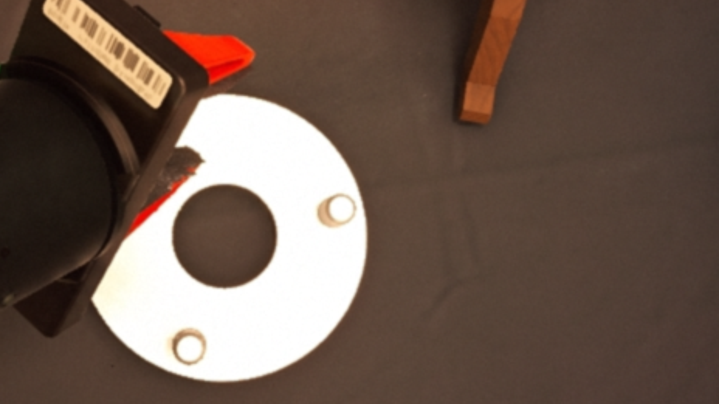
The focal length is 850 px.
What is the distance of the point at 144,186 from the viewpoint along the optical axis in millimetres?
236

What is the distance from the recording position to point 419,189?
43.3cm

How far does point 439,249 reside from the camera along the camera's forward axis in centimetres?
43.2

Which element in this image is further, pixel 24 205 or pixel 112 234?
pixel 112 234

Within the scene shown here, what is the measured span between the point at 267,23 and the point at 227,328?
6.02 inches

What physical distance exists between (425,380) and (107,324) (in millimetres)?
157

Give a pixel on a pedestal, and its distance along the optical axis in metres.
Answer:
(490,41), 0.414 metres

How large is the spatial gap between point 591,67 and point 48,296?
12.15 inches

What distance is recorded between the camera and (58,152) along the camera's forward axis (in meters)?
0.212

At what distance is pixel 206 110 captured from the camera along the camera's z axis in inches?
16.12

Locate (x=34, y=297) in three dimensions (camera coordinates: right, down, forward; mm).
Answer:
(-102, 30, 263)

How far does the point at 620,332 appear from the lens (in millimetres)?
445

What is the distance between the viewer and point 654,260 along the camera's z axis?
0.451 metres

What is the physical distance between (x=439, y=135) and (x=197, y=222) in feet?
0.425

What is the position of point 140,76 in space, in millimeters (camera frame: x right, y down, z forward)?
(-56, -32, 216)

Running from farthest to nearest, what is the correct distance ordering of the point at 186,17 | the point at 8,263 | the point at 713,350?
1. the point at 713,350
2. the point at 186,17
3. the point at 8,263

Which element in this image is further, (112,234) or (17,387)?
(17,387)

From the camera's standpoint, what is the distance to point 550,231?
44.3cm
